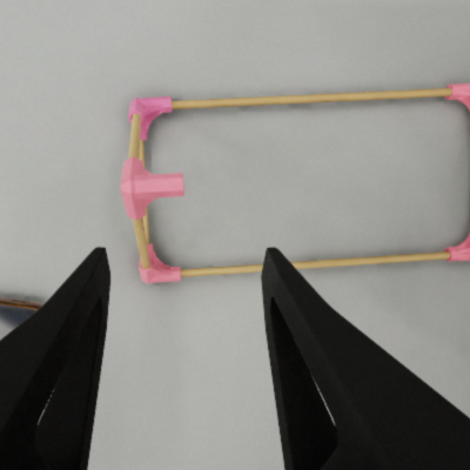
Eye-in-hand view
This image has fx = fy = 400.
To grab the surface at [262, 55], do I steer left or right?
right
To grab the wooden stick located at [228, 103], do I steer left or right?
right
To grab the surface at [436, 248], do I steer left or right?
right
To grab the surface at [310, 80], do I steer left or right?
right
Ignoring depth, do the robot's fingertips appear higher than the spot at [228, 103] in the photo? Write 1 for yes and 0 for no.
0
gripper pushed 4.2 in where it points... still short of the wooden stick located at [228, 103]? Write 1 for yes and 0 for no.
1
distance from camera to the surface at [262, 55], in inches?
9.5 in
